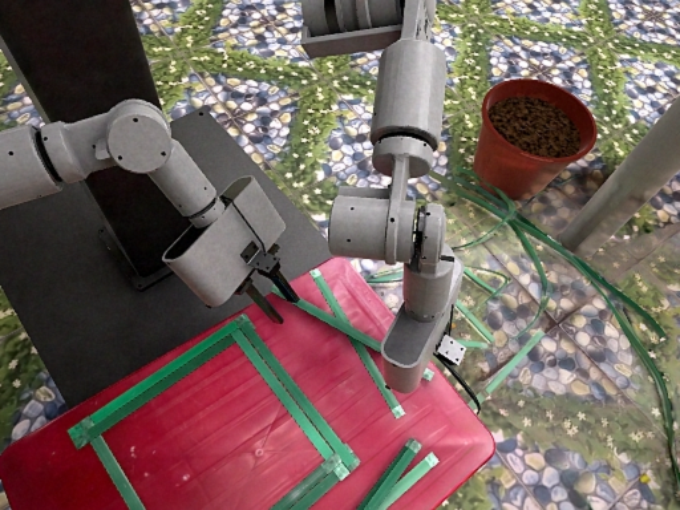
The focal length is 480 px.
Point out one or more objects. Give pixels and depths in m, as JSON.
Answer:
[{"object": "reddish-brown container", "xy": [493, 165], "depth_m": 1.421}, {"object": "green strip", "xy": [306, 306], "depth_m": 0.756}, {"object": "grey post", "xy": [639, 179], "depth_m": 1.137}]

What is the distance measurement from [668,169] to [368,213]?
96.9 cm

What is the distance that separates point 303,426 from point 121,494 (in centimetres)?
24.4

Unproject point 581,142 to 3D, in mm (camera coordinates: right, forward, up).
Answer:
(696, 1397, 324)

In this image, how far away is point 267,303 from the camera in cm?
68.7

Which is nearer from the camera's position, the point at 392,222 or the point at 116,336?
the point at 392,222

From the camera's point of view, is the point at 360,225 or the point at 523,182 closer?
the point at 360,225

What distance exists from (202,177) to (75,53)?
19.4 cm

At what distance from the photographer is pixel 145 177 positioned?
0.757 m

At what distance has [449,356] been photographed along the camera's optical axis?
616 mm

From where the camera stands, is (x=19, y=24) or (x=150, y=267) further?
(x=150, y=267)

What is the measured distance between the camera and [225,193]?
655mm

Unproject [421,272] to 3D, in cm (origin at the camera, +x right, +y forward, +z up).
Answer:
(8.1, 47.7, -1.8)

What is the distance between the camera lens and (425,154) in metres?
0.461

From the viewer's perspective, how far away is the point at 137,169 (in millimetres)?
477

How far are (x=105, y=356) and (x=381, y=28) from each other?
0.729 meters

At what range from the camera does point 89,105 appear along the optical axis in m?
0.607

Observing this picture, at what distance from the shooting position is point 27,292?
3.036 ft
